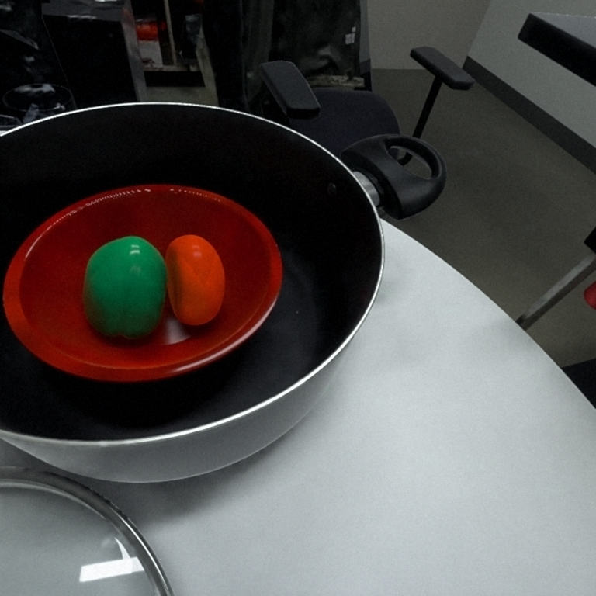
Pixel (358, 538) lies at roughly 0.200m from the camera.
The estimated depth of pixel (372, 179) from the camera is 0.245m.
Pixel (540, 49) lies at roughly 0.294m from the camera.
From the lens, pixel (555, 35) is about 0.281m away.
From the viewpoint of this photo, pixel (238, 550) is 0.190m away.
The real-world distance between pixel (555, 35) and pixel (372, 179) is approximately 0.201m.
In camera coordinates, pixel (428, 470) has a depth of 0.227m.
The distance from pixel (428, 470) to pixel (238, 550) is 0.123m.
